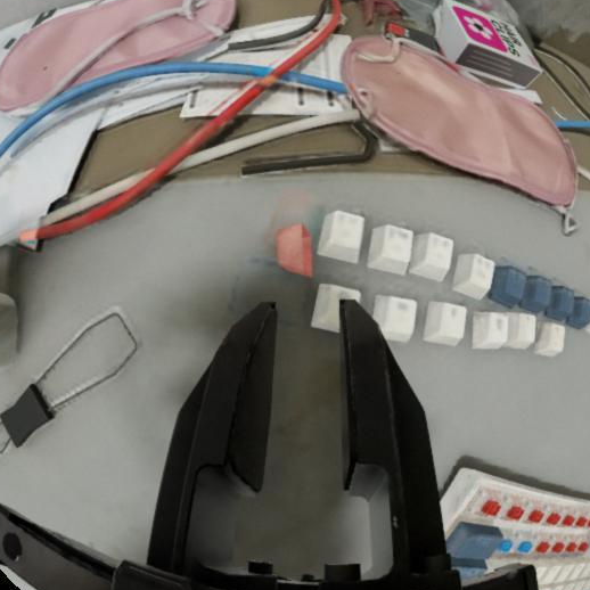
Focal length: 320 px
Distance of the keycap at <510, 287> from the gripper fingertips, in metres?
Around 0.103 m, I'd say.
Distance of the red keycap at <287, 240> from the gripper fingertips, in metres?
Around 0.032 m, I'd say.
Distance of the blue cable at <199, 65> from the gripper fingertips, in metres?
Around 0.126 m, I'd say.
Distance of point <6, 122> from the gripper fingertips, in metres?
Around 0.218 m, I'd say.
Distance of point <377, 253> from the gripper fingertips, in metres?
Around 0.047 m, I'd say.
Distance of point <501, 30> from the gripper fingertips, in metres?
Around 0.244 m, I'd say.
